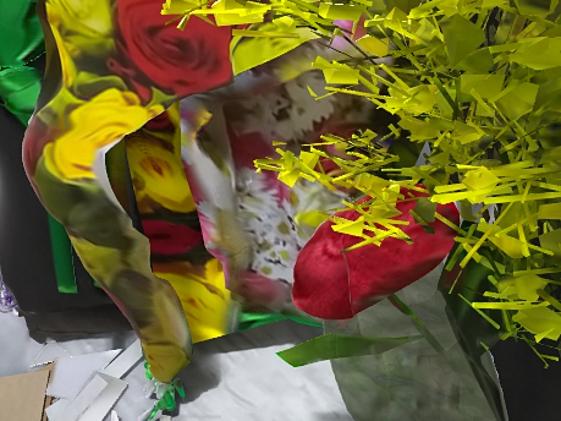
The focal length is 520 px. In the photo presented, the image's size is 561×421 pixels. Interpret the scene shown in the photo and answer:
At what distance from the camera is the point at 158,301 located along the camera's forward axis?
271mm

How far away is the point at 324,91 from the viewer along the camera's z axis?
0.232m

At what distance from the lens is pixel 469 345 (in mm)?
209

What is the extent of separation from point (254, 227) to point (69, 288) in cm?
10.7

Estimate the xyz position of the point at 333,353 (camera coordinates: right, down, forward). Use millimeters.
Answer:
(25, 69, 252)

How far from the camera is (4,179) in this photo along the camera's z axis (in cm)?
29.9

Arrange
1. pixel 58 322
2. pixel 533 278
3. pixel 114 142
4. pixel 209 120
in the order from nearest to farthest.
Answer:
pixel 533 278, pixel 114 142, pixel 209 120, pixel 58 322

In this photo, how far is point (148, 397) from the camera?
30.3 cm

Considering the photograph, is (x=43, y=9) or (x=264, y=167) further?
(x=43, y=9)

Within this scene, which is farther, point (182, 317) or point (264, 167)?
point (182, 317)

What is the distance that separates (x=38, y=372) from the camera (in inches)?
12.89

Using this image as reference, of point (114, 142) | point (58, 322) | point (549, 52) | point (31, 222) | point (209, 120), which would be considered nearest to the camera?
point (549, 52)

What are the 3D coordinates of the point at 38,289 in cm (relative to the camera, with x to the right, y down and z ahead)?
(-14.7, 4.8, 31.3)

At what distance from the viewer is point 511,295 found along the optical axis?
13.9 cm

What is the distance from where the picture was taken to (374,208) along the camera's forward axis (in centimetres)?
14.7

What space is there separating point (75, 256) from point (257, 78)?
15.0cm

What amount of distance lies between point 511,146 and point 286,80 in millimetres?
115

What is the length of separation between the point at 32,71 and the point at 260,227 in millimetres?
142

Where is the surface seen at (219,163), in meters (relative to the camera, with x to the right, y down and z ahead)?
(-0.032, -0.024, 0.272)

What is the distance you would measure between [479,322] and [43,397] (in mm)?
264

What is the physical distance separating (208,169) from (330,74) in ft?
0.528

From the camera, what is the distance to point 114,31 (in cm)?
23.4

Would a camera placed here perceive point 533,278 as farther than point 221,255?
No
